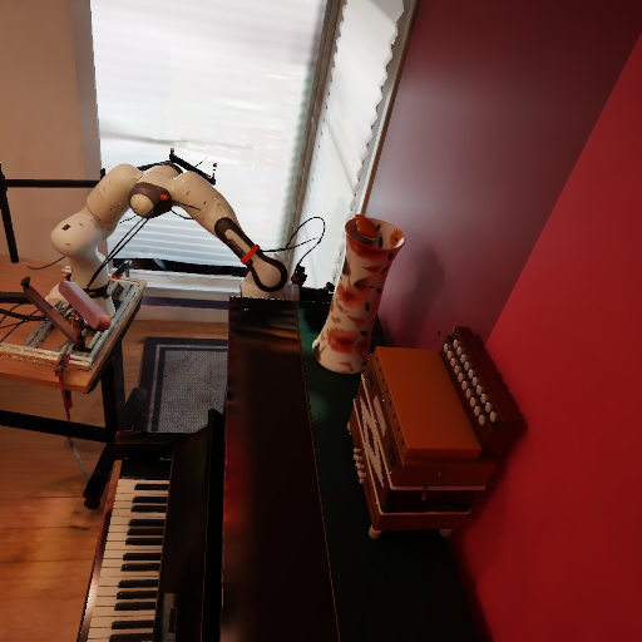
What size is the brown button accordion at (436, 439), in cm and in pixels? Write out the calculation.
Physical span ≈ 32.1 cm
Opposite edges: (418, 348), (454, 528)
Span in the image = √((454 − 418)² + (528 − 348)²) = 184 px
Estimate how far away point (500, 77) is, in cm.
95.9
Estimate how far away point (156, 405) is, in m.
2.712
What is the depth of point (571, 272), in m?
0.742
